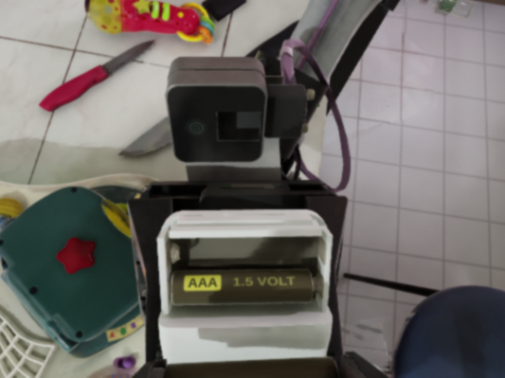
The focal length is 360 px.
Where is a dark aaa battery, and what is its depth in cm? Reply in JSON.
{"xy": [256, 291], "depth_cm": 10.7}
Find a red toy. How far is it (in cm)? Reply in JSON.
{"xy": [152, 13], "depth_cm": 47.1}
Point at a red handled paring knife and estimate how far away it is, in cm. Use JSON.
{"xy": [63, 96], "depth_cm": 47.2}
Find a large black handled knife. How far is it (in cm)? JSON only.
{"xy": [162, 135], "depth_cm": 46.7}
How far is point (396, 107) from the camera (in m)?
1.771
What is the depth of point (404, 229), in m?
1.620
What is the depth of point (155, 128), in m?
0.469
